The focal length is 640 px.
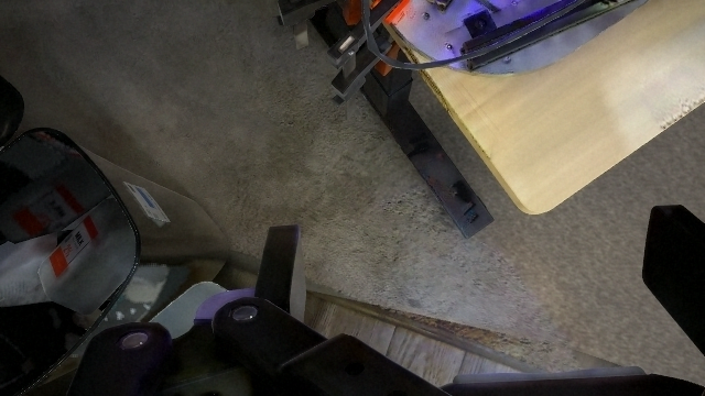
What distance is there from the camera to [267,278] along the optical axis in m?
0.131

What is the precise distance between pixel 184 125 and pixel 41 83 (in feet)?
1.122

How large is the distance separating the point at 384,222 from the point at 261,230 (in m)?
0.267

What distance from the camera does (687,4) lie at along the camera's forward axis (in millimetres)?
652

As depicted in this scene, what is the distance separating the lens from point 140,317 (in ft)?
3.299

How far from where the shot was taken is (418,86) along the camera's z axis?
55.53 inches

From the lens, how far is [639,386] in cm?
9.5

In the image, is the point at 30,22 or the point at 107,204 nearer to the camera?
the point at 107,204

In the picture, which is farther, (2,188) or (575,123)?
(2,188)

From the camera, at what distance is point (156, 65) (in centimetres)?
143.3

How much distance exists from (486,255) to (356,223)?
0.285m

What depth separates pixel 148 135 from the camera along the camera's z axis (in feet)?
4.637

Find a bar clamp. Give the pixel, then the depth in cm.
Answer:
[355, 65], 68.6 cm

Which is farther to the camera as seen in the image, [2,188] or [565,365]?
[565,365]

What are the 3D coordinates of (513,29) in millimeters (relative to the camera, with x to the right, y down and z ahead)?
(155, -162, 614)

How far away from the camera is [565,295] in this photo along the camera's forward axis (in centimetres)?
134.7

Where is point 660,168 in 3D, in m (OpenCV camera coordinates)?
(0.660, -0.063, 1.373)

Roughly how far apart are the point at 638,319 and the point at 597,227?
0.208m
